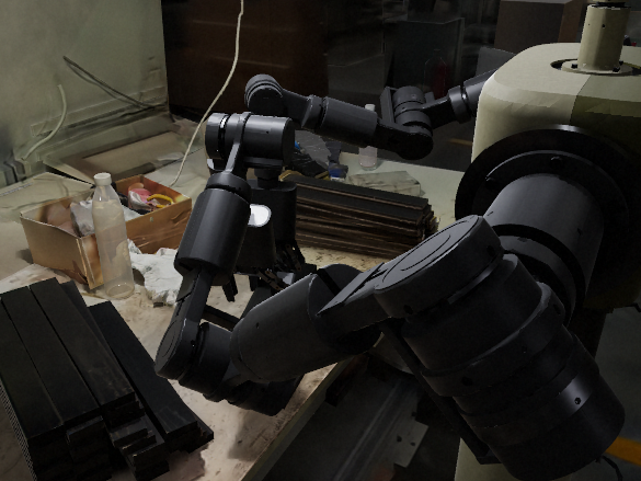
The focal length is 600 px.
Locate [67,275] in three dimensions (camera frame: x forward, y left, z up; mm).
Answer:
(1408, 604, -84)

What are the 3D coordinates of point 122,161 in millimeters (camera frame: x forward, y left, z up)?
(2053, 690, 275)

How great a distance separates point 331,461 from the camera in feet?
6.593

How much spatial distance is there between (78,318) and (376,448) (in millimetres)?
1347

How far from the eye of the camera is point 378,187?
1824mm

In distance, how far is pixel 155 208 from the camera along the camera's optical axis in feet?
5.181

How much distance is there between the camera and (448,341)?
0.357 meters

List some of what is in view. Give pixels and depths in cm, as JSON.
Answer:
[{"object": "tall cloudy plastic bottle", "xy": [119, 272], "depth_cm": 130.2}, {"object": "black board", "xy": [410, 203], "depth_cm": 146.5}]

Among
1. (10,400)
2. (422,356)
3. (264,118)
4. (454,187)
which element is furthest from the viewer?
(454,187)

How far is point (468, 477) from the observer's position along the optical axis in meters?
0.897

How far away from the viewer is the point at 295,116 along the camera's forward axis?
1.004 meters

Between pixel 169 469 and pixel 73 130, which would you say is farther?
pixel 73 130

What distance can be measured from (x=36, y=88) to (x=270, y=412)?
1.722 m

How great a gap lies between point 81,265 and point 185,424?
0.609 metres

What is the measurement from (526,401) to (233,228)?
38.7 cm

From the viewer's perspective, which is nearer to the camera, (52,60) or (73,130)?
(52,60)

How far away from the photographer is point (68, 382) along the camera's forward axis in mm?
858

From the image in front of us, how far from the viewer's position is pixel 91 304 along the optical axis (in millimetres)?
1315
